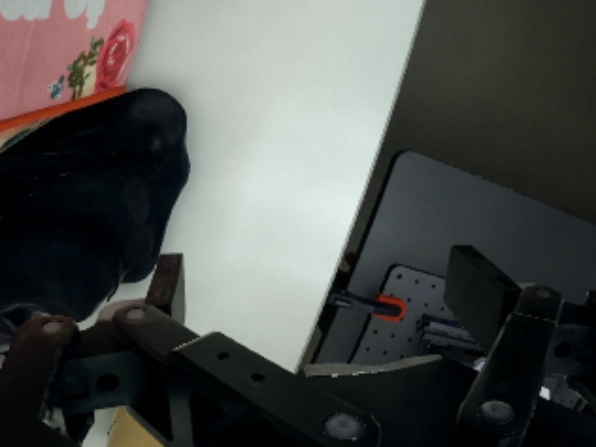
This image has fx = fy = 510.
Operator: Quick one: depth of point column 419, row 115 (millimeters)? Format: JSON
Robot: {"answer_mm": 1458}
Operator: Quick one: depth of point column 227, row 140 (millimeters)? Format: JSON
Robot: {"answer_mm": 479}
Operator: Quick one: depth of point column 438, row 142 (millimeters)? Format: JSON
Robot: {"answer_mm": 1488}
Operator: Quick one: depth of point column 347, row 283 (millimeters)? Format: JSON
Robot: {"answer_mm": 608}
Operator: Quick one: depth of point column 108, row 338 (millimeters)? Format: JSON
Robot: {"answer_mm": 107}
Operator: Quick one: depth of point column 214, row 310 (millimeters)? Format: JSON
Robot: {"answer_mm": 522}
